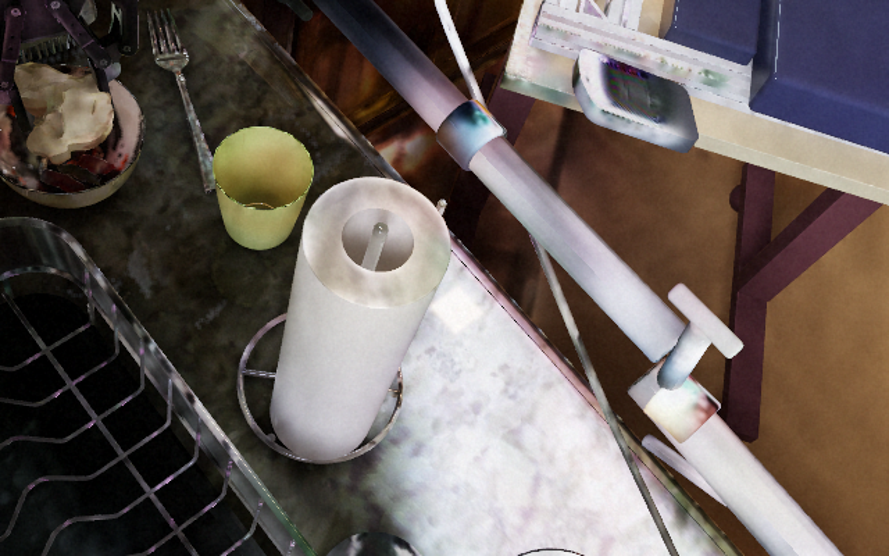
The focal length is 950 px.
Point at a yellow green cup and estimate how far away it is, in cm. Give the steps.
Location: (274, 160)
Opposite edges: (254, 126), (277, 244)
Span in pixels = sqrt((277 - 254)**2 + (244 - 126)**2) = 120 px
True span ~ 9.7 cm
Depth = focal length * true span / span in pixels = 950 * 9.7 / 120 = 76.8 cm
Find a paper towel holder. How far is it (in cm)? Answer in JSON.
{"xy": [332, 384], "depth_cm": 57.2}
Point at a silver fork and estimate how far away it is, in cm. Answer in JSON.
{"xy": [181, 61], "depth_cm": 85.2}
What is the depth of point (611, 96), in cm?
106.7
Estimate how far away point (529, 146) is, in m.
2.071
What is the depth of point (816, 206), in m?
1.647
